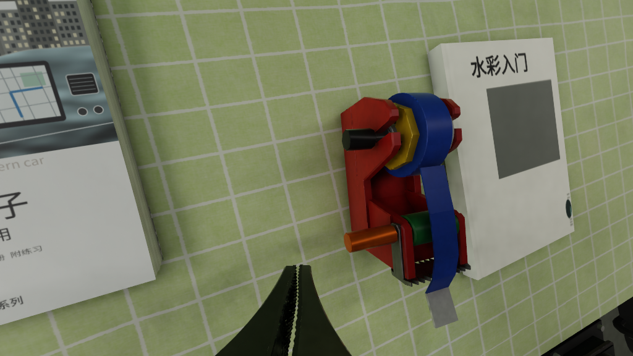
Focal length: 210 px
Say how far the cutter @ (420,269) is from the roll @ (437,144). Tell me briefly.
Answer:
Straight line: 90 mm.
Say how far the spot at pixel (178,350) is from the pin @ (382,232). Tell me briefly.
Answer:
Straight line: 197 mm.
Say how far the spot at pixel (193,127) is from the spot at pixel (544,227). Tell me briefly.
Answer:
Straight line: 421 mm.
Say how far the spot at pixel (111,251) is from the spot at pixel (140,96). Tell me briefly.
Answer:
Straight line: 117 mm.
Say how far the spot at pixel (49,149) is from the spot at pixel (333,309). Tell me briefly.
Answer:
Straight line: 256 mm.
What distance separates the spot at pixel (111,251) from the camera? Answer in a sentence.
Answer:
The spot at pixel (111,251) sits about 148 mm away.
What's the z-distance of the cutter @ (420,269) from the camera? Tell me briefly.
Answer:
Roughly 156 mm.
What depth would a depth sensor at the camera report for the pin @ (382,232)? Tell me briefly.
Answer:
About 141 mm from the camera.
